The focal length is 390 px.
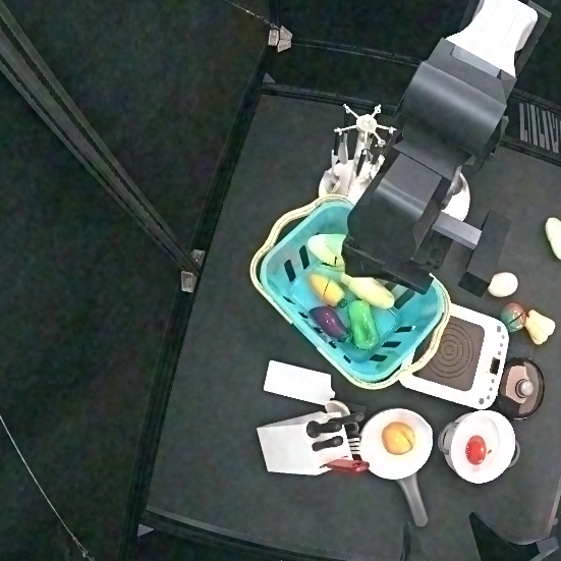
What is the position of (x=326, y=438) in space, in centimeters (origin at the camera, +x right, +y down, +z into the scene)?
(5.8, 20.2, 47.5)

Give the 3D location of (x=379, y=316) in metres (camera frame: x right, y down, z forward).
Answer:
(0.162, 0.058, 0.632)

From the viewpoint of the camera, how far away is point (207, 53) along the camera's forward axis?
510mm

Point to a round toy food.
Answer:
[399, 444]

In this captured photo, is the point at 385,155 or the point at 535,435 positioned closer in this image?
the point at 535,435

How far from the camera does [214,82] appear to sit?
57.0 cm

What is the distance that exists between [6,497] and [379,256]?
0.393 metres

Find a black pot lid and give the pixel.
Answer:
[526,386]

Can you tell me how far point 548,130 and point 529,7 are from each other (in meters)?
0.570

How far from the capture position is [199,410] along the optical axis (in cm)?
60.9

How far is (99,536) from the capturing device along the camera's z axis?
445 millimetres

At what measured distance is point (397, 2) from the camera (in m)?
0.663

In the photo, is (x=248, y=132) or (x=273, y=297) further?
(x=248, y=132)

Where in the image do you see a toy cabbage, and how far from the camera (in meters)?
(560,246), 0.611 meters

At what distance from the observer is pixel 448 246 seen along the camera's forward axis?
0.378 meters

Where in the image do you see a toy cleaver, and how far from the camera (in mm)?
(305,385), 607 mm

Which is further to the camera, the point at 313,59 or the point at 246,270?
the point at 313,59

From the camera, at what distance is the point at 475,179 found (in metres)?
0.698

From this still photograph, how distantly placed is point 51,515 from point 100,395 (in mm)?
160

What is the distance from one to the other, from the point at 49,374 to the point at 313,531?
47.2cm

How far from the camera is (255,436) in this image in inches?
23.38
